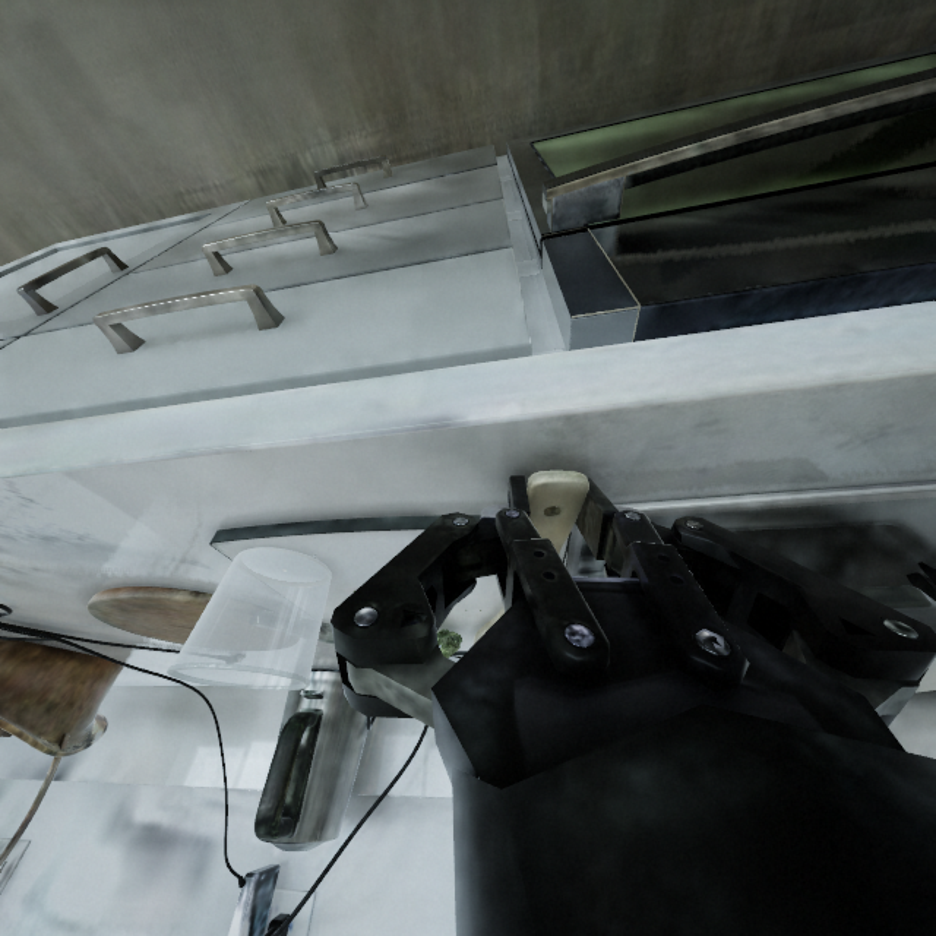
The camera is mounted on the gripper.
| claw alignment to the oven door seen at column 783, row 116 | 7in to the right; 8in up. |
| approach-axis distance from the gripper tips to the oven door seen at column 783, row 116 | 6in. |
